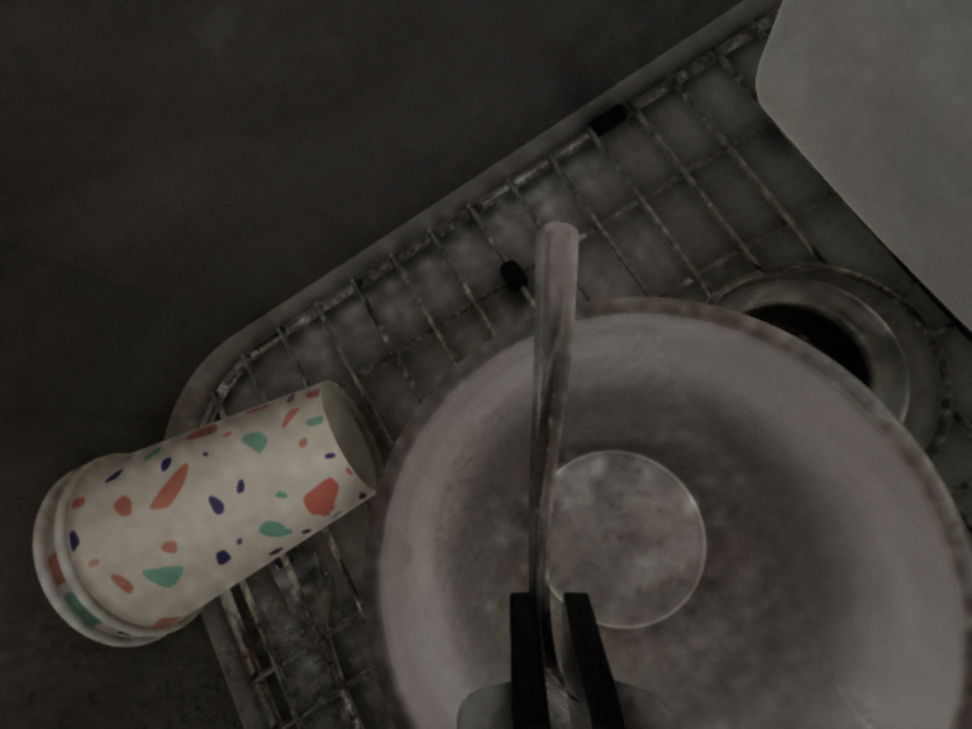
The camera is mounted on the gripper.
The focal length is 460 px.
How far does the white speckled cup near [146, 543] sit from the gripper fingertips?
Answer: Around 16.2 cm
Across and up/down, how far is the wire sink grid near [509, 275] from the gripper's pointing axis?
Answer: Left: 0.4 cm and up: 8.1 cm
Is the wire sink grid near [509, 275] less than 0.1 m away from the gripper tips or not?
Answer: No
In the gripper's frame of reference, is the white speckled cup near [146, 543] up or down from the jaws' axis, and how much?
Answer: Down: 1.4 cm
